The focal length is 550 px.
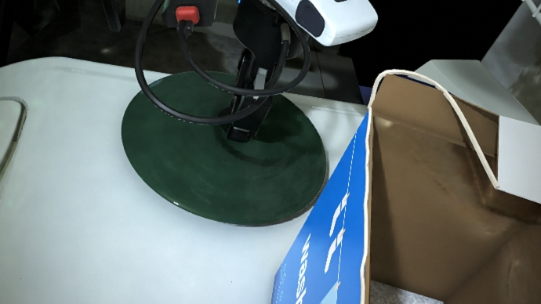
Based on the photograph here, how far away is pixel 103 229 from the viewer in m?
0.542

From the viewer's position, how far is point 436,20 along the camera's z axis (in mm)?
2293

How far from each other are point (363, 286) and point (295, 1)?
0.865 ft

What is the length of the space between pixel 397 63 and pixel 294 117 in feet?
6.150

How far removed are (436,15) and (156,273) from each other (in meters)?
2.040

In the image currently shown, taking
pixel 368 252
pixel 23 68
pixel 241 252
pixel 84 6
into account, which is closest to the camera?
pixel 368 252

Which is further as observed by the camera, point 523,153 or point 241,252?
point 241,252

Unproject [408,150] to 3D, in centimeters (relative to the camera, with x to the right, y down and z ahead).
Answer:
(10.1, -0.1, 39.8)

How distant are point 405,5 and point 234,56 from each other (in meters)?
0.758

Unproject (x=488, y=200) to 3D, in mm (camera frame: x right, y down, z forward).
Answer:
(168, 37, 421)

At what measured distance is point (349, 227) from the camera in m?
0.342

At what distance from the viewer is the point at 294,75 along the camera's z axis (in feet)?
7.177

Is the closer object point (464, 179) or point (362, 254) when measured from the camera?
point (362, 254)

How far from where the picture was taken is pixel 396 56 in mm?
2422

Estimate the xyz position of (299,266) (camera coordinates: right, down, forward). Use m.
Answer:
(0.024, 0.095, 0.456)

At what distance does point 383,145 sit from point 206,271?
239mm

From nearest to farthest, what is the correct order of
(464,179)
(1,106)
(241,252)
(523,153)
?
(523,153)
(464,179)
(241,252)
(1,106)

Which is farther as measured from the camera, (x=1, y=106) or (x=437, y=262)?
(x=1, y=106)

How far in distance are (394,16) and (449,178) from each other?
77.75 inches

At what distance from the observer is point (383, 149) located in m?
0.401

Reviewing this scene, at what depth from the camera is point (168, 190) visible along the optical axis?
0.559 m

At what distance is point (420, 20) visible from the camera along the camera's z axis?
2.287 meters

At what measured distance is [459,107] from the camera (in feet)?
1.157
